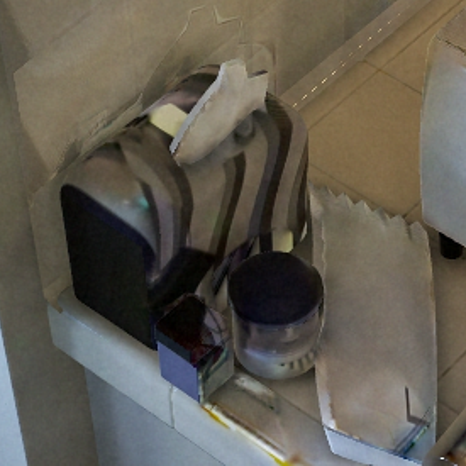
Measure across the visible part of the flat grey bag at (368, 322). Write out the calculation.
Real size ≈ 7.7 cm
Endpoints: (323, 324), (435, 320)
Apparent size = sqrt((435 - 323)^2 + (324 - 320)^2) = 112 px
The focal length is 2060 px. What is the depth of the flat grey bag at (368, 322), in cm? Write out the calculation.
Distance = focal length * real size / apparent size = 2060 * 7.7 / 112 = 141.6 cm
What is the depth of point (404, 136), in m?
1.55
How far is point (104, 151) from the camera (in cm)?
136.3
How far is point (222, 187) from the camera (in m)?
1.36
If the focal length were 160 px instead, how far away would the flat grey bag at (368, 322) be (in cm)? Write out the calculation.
Distance = focal length * real size / apparent size = 160 * 7.7 / 112 = 11.0 cm
